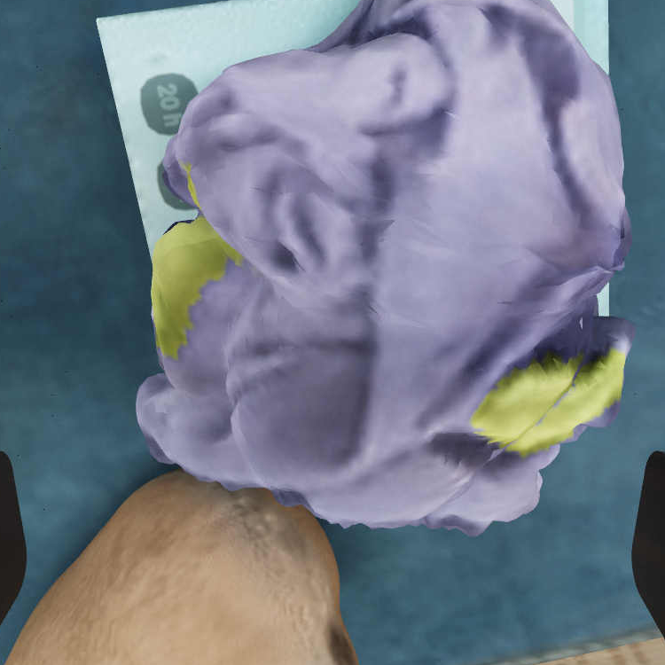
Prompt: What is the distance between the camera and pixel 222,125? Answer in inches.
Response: 6.2 inches

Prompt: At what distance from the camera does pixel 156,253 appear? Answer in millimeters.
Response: 198 millimeters

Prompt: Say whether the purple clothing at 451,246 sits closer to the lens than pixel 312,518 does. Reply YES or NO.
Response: YES

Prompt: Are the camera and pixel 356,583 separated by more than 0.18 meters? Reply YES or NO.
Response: YES

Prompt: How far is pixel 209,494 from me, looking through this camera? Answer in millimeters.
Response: 329 millimeters

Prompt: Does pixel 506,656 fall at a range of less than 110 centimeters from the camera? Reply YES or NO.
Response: YES

